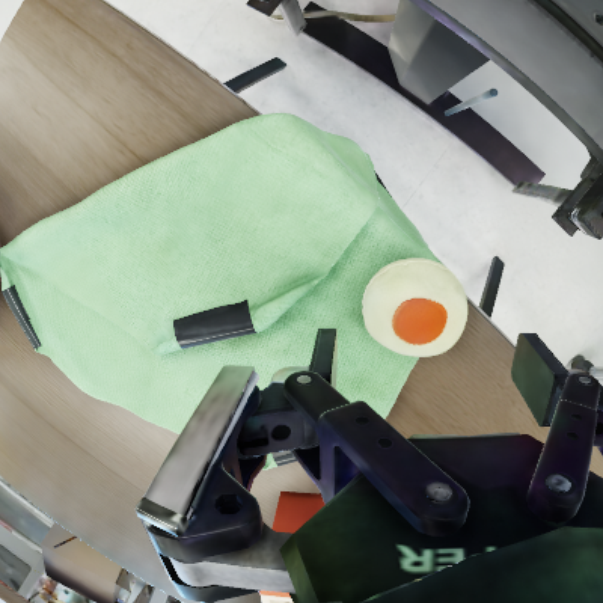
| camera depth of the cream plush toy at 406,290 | 195 mm |
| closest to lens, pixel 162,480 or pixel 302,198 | Pixel 162,480 |
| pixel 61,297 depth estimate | 264 mm |
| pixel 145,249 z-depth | 240 mm |
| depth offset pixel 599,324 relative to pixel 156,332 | 663 mm |
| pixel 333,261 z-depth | 227 mm |
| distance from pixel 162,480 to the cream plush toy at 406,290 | 147 mm |
